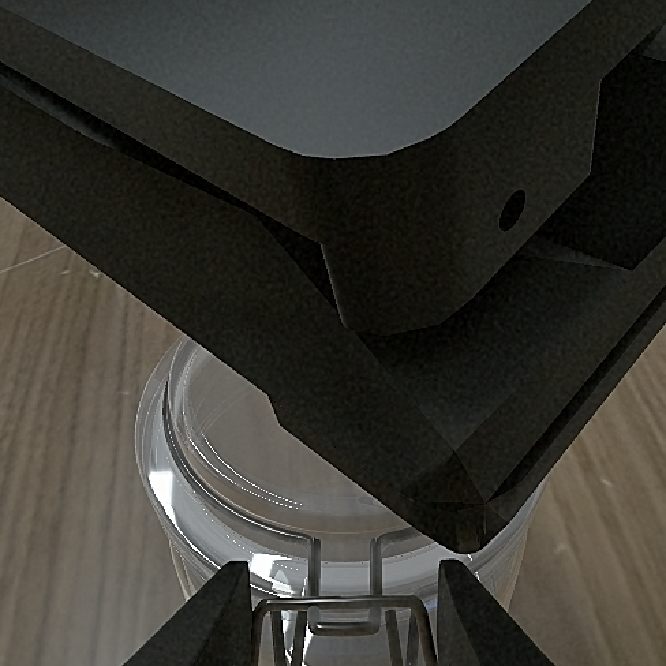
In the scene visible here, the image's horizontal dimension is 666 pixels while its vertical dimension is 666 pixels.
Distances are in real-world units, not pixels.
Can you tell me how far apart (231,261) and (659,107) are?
0.039 m

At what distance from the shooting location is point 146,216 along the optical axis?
6.1 cm

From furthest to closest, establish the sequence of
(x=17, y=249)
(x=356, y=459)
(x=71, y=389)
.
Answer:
(x=17, y=249), (x=71, y=389), (x=356, y=459)

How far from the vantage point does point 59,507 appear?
228 millimetres

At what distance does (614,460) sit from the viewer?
0.765 feet

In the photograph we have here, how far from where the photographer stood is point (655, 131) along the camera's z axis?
63mm

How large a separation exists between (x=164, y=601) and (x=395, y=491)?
0.170 metres

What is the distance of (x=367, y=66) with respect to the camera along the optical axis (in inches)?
1.45

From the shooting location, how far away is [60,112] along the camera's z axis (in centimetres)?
5.1

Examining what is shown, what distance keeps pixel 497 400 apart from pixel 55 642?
188mm

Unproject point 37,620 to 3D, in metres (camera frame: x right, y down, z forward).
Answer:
(-0.077, 0.075, 0.203)

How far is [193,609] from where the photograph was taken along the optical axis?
0.092 m

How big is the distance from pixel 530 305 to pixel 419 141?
0.063 feet

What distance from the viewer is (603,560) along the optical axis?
0.209m

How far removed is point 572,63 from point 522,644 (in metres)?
0.064

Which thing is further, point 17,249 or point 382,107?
point 17,249

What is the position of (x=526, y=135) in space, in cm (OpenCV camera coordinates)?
(1.0, -1.0, 3.9)

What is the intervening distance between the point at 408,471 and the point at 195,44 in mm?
29

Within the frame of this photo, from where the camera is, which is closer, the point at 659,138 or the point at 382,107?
the point at 382,107

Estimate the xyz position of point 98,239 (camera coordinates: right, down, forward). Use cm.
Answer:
(-2.1, -0.8, 6.9)

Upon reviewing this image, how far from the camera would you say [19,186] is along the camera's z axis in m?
0.076

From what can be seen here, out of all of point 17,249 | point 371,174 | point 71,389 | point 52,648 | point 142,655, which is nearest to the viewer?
point 371,174

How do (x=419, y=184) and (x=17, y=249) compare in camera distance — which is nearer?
(x=419, y=184)
